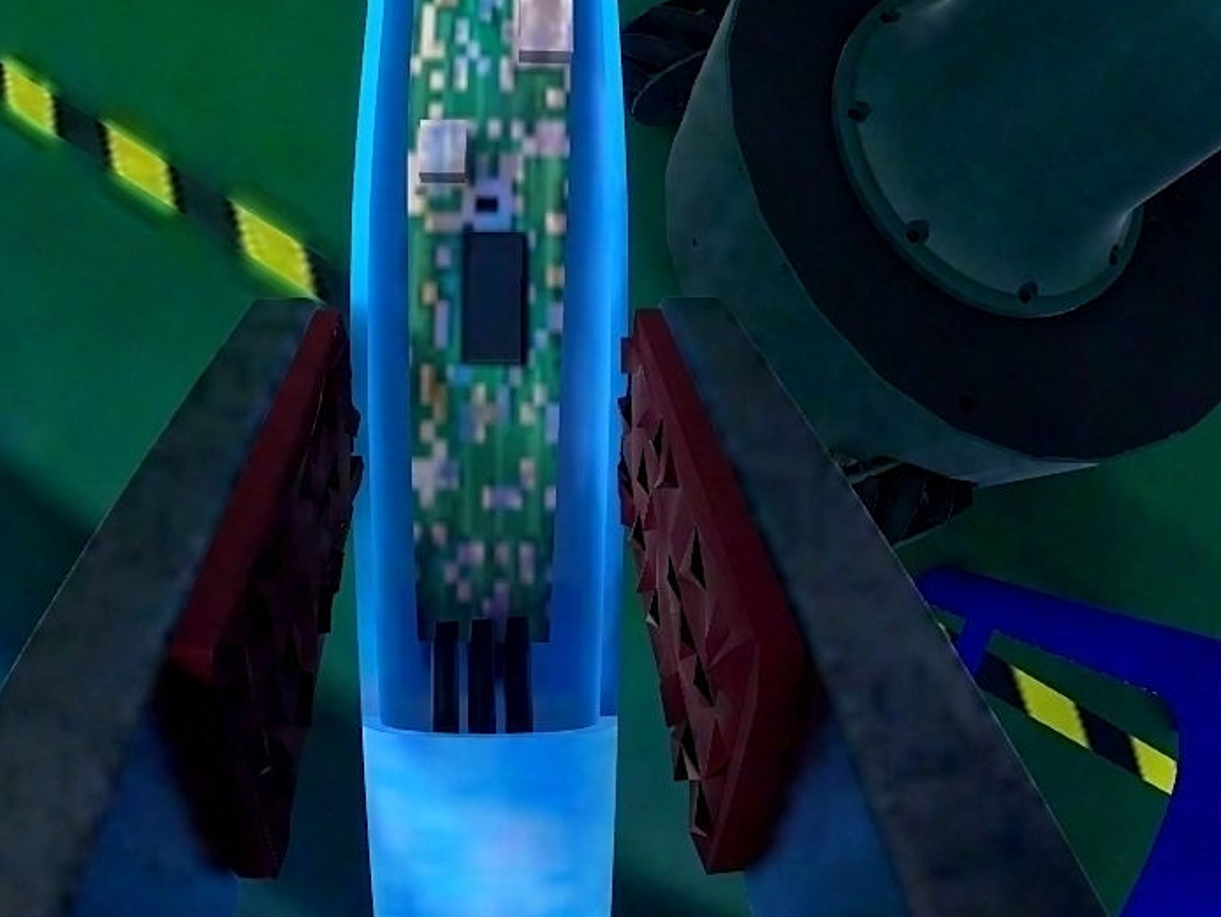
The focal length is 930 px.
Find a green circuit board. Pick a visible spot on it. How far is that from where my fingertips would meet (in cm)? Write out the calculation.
Where the fingertips would meet: at (488, 400), depth ≈ 7.5 cm
Green circuit board: at (512, 129), depth ≈ 8.2 cm
Ahead = object depth - fingertip depth = 8.2 - 7.5 = 0.7 cm
Right of the fingertips ≈ 0.2 cm
Down from the fingertips ≈ -2.4 cm
Straight-line distance = sqrt(ahead^2 + right^2 + down^2) = sqrt(0.7^2 + 0.2^2 + (-2.4)^2) = 2.5 cm
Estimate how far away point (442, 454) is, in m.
0.078
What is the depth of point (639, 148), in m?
0.848
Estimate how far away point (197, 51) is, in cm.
84.3
